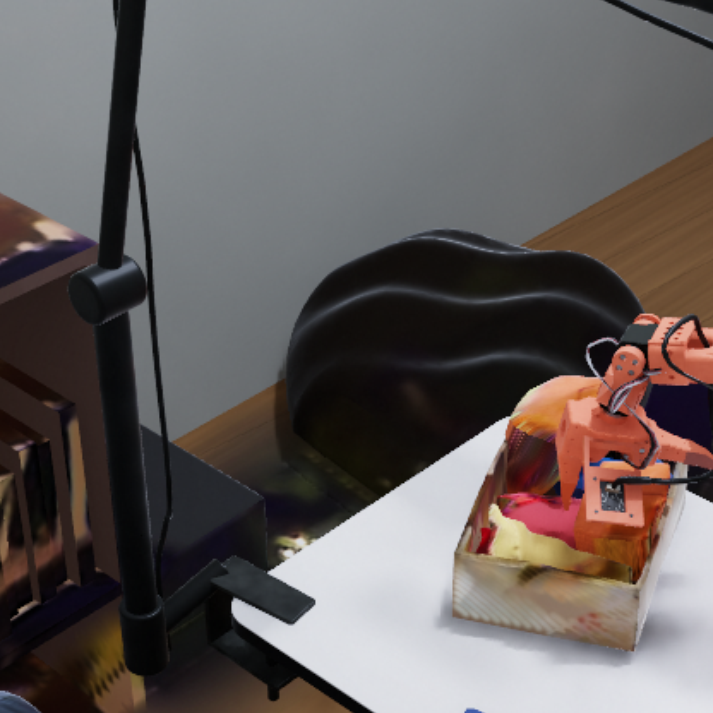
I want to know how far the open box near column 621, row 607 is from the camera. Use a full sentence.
The depth of the open box near column 621, row 607 is 1.29 metres.

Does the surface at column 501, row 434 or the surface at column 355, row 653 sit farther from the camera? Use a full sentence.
Depth comparison of the surface at column 501, row 434 and the surface at column 355, row 653: the farther is the surface at column 501, row 434.

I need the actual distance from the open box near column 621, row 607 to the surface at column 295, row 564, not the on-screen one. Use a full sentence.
The real-world distance between the open box near column 621, row 607 and the surface at column 295, row 564 is approximately 0.28 metres.

